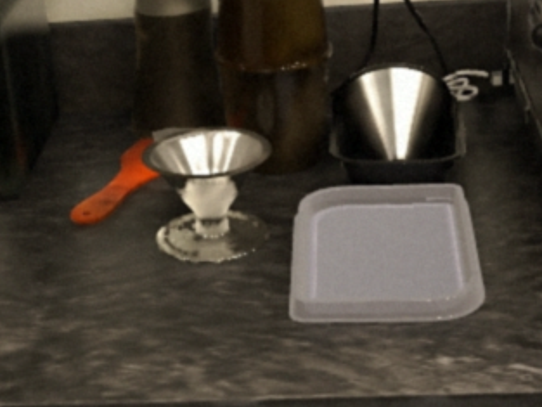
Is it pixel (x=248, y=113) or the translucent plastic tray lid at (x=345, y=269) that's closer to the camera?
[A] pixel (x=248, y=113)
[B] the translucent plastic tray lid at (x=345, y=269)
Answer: [B] the translucent plastic tray lid at (x=345, y=269)
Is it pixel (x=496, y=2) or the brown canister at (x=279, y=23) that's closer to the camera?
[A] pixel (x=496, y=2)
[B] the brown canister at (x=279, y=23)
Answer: [B] the brown canister at (x=279, y=23)
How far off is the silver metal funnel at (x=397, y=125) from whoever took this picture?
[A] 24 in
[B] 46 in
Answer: [B] 46 in
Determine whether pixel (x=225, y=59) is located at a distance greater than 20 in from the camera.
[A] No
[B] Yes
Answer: [B] Yes
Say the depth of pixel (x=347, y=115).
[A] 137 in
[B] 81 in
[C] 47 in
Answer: [C] 47 in
